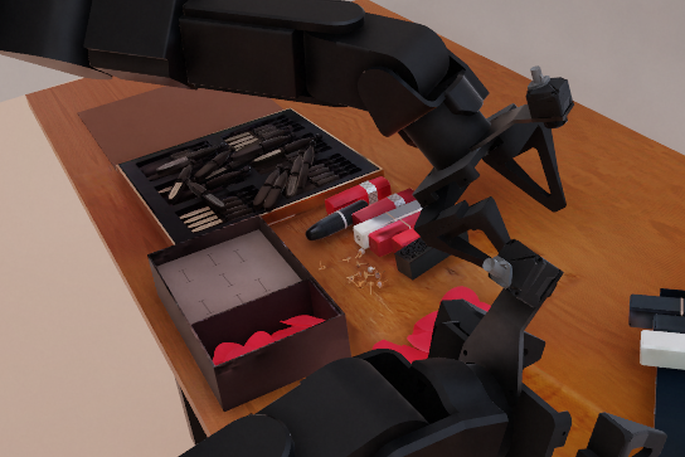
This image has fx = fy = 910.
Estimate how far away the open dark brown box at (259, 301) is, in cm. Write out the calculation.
Actual size ≈ 12.8 cm
Edge pixels: (181, 336), (313, 277)
Apparent size = sqrt((313 - 181)^2 + (336 - 277)^2) = 145 px
Depth = focal length * actual size / apparent size = 910 * 12.8 / 145 = 80.3 cm
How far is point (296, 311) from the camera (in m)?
0.82
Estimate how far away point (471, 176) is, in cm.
68.2
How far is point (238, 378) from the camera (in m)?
0.74
